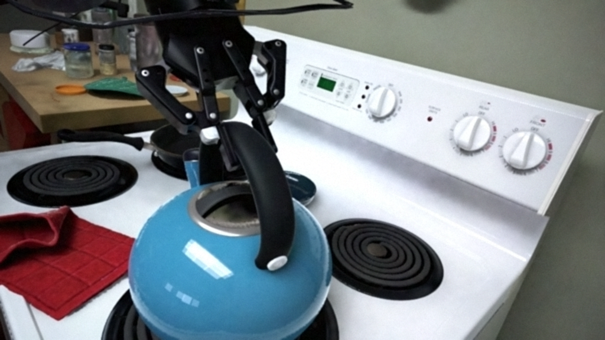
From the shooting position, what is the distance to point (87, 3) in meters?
0.403

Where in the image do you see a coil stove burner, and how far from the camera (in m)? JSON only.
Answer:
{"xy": [375, 262], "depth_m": 0.535}

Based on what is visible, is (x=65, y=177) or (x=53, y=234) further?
(x=65, y=177)

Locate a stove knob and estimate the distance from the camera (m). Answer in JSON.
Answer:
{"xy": [379, 98], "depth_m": 0.646}

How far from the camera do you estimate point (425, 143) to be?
0.612 m

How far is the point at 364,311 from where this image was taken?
1.518 feet

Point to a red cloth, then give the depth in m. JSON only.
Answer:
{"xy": [51, 245], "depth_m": 0.459}

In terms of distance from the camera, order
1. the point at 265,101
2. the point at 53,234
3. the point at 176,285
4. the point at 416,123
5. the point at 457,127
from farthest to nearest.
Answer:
the point at 416,123
the point at 457,127
the point at 53,234
the point at 265,101
the point at 176,285

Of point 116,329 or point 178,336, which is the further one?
point 116,329

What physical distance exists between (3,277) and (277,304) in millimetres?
334

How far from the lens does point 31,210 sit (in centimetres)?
56.2

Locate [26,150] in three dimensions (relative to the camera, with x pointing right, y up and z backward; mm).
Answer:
(-521, 37, -720)

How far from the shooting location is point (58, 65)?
1313 mm

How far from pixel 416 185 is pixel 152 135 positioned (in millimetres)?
520

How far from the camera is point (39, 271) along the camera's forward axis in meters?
0.441

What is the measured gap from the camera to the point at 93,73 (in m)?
1.268

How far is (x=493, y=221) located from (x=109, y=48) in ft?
4.146

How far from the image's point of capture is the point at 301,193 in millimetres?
708

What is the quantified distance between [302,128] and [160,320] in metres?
0.616

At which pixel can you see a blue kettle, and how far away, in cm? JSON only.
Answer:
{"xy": [188, 260], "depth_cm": 31.5}

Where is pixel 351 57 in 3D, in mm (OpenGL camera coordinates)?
(93, 212, -721)
